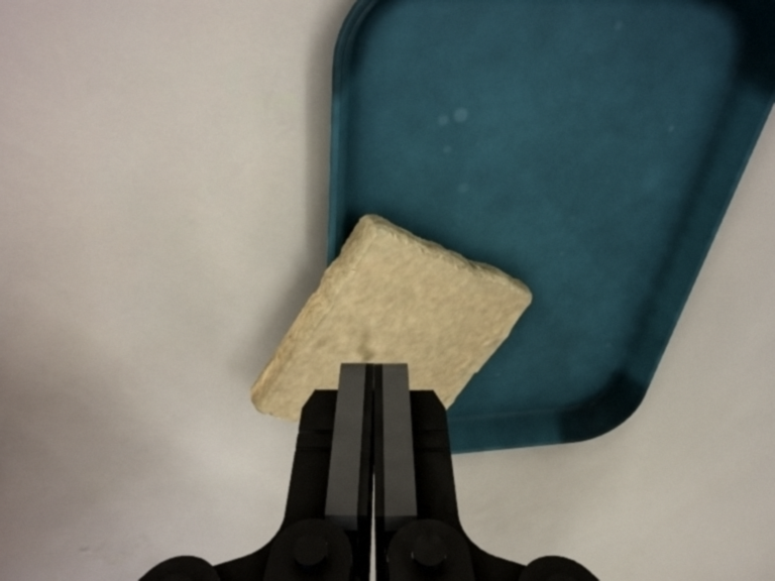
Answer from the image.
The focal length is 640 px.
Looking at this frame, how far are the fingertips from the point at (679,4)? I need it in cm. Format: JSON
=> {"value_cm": 19.7}
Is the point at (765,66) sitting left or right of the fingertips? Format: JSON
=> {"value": "right"}
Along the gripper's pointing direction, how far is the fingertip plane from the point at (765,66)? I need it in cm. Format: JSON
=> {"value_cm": 15.5}
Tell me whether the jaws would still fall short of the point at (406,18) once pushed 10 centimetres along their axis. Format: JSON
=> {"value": true}
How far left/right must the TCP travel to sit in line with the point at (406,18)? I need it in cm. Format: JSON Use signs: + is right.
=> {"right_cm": 0.9}
